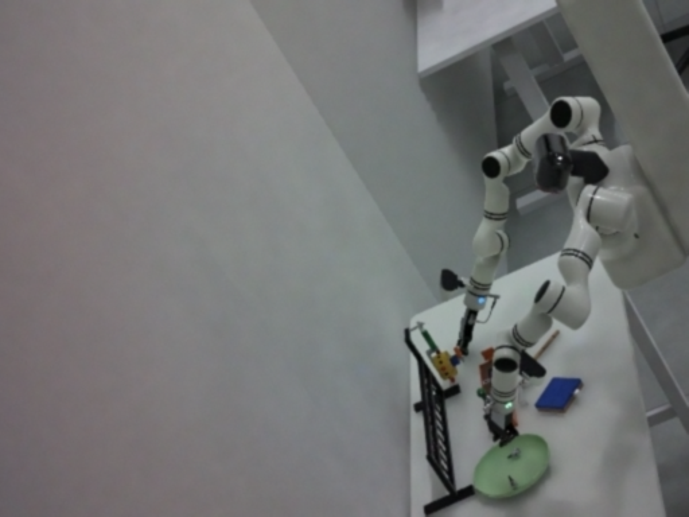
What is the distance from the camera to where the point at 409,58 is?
239.97 inches

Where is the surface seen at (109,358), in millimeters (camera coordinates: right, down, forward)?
(-405, 173, 2922)

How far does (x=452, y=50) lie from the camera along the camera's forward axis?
6011 millimetres

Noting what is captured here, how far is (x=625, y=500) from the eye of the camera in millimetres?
3671

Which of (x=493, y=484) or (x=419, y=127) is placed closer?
(x=493, y=484)

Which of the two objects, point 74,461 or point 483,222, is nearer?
point 74,461

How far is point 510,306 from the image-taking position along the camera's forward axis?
4.509 meters

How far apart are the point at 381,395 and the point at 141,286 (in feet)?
3.860

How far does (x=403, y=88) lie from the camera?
5805mm

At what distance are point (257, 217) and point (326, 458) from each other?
1.971 feet

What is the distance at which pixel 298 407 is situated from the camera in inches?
143.64

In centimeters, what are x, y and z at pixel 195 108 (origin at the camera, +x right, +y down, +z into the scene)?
(-33.7, -34.0, 383.4)

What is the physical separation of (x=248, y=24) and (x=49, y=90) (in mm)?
1384

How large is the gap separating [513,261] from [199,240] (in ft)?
9.141

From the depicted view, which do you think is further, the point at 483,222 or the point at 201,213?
the point at 483,222

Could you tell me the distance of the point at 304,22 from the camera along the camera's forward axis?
16.378ft

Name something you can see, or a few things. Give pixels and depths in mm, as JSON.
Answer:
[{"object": "green plate", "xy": [494, 466], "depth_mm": 3992}, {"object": "box", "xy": [556, 393], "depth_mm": 4060}, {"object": "yellow cylinder", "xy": [438, 360], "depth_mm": 4309}, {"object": "railing", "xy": [424, 403], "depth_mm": 4096}]

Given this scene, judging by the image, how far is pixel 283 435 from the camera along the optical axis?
3.504 m
